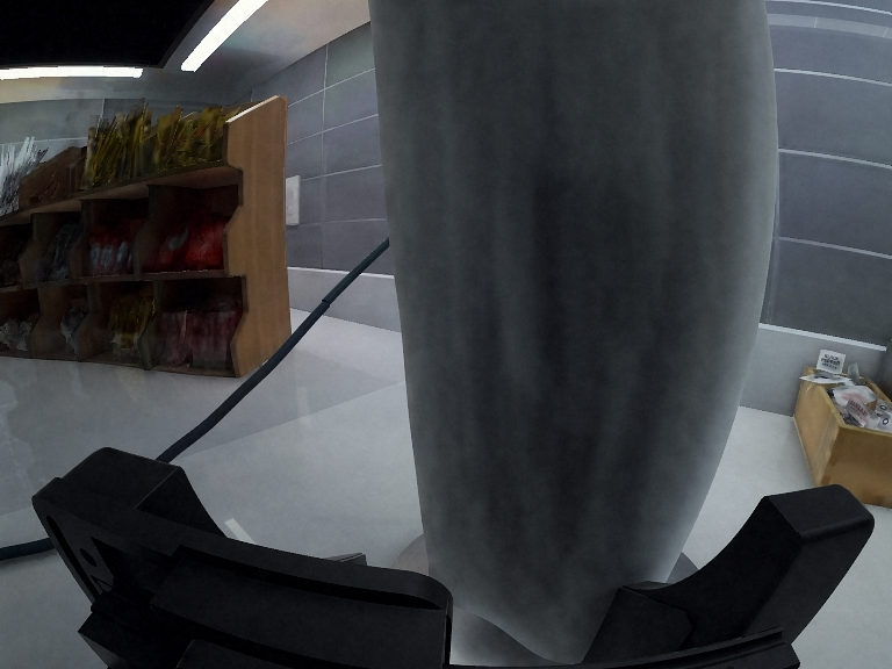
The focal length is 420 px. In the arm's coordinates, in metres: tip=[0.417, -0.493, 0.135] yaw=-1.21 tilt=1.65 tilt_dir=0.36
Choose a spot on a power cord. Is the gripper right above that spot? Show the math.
Power cord: pixel (235, 396)
Going straight down, the gripper lands at: (460, 633)
Offset right in the picture ≈ -0.177 m
Offset up in the picture ≈ 0.140 m
Picture right, in the arm's axes = (cos(yaw), sin(yaw)) = (cos(-1.21), sin(-1.21)) = (0.353, -0.936)
Picture up, in the arm's axes = (-sin(yaw), cos(yaw)) = (0.936, 0.353)
Move = offset right × picture right + offset up × picture up = -0.177 × (0.353, -0.936) + 0.140 × (0.936, 0.353) = (0.069, 0.215) m
Target = tip + move = (0.417, -0.493) + (0.069, 0.215) = (0.486, -0.278) m
Distance to move = √(0.069² + 0.215²) = 0.226 m
Lined up (within 0.02 m)? 0.226 ≥ 0.02, so no
